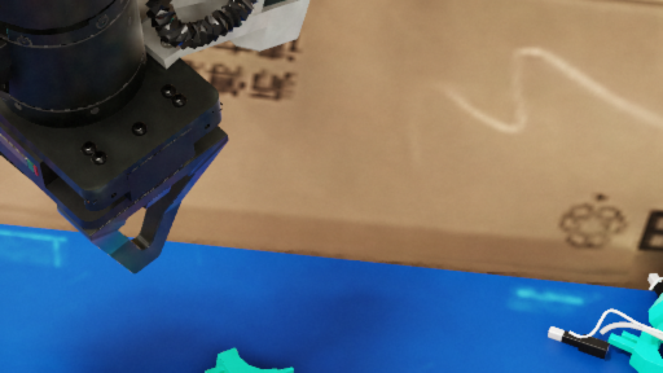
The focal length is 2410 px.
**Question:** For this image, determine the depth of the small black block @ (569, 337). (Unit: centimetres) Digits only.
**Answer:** 111.6

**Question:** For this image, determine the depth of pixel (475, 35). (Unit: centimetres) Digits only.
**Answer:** 105.5

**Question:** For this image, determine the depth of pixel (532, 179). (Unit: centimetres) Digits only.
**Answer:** 111.9

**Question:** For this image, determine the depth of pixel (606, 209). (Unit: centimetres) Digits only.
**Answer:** 113.5

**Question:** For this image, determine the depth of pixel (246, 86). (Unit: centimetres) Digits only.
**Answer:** 107.7

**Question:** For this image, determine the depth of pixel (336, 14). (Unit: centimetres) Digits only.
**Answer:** 104.7

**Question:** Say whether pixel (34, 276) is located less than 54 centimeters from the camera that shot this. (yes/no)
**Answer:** no

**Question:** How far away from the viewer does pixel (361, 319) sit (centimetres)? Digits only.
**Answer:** 111.1

